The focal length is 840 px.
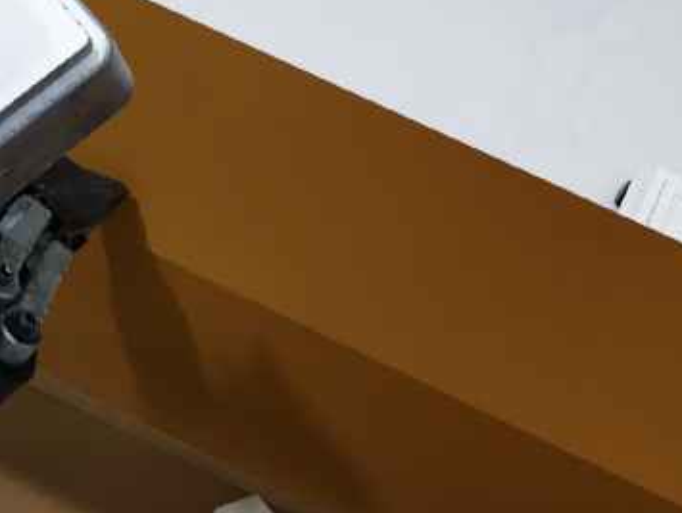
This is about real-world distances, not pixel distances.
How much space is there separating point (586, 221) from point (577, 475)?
8.5 cm

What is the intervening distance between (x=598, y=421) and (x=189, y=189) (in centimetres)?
15.6

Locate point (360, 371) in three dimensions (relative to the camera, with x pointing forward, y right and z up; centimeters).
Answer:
(29.0, 0.6, -3.9)

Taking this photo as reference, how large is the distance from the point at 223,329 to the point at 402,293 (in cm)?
6.5

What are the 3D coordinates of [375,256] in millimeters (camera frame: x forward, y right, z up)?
(283, 11, 0)

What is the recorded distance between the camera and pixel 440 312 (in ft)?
0.93

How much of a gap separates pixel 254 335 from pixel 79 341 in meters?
0.08

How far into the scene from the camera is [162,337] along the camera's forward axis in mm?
310

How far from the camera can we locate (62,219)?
8.73 inches

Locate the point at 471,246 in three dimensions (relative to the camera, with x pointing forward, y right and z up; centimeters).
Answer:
(28.3, 4.3, 0.4)

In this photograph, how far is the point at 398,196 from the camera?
0.28m

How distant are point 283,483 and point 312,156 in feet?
0.47

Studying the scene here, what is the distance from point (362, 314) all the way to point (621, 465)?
0.10 metres

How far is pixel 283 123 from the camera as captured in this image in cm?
28.3

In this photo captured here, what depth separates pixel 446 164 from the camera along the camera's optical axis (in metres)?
0.28

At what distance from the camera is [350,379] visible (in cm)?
29.4

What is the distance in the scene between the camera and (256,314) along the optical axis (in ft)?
0.94

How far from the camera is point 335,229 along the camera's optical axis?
0.929 feet
